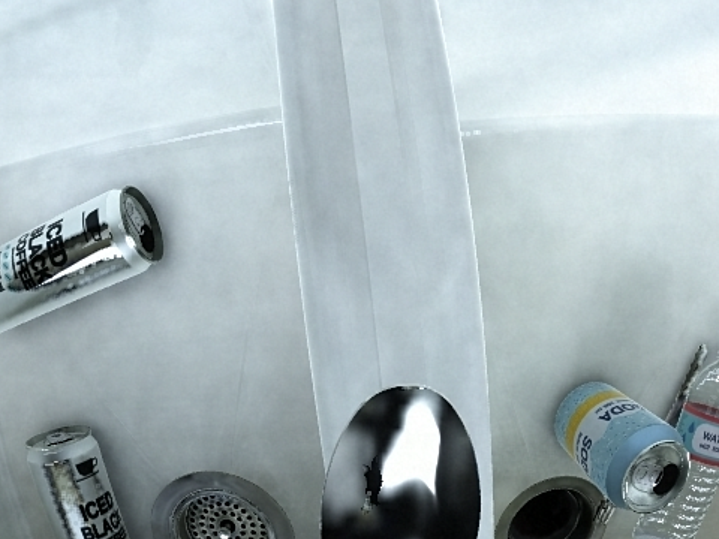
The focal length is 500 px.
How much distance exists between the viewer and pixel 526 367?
1.259 ft

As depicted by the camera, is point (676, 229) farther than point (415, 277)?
Yes

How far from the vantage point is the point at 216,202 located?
1.086 ft

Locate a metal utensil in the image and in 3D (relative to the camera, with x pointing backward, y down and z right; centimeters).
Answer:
(411, 467), at (-8.7, 3.6, 1.0)

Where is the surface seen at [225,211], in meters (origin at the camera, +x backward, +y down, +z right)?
(-0.331, -0.039, -0.091)

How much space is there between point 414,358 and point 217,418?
250mm

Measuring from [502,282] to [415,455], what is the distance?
310mm

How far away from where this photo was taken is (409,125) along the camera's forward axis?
5.24 inches

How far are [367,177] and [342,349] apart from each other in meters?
0.047

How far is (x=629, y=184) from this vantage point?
373 millimetres

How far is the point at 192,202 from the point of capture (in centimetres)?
33.1

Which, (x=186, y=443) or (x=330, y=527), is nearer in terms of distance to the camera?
(x=330, y=527)

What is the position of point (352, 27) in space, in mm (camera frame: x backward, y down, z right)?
(-133, -69, -2)

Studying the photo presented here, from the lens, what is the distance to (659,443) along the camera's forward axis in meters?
0.263

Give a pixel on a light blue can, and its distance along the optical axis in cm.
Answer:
(620, 448), 27.8 cm

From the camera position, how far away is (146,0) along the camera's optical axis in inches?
6.11

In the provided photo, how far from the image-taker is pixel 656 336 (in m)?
0.383

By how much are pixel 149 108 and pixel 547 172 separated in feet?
0.961

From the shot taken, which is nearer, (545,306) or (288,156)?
(288,156)
